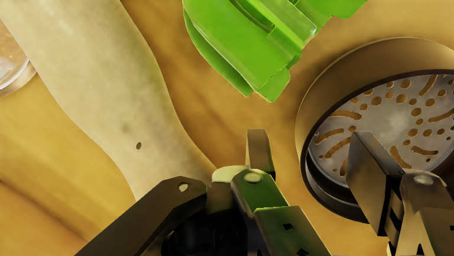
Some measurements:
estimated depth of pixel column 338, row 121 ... 0.194 m
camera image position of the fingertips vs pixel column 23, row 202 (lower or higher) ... higher
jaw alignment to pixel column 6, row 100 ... left: 0.122 m / up: 0.014 m
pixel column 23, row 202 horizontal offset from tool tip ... left: 0.126 m
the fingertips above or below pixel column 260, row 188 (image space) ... above
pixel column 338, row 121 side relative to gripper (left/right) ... right
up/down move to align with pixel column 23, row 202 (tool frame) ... down: 0.038 m
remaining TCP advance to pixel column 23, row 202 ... 0.027 m
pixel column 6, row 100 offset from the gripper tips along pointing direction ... 0.022 m
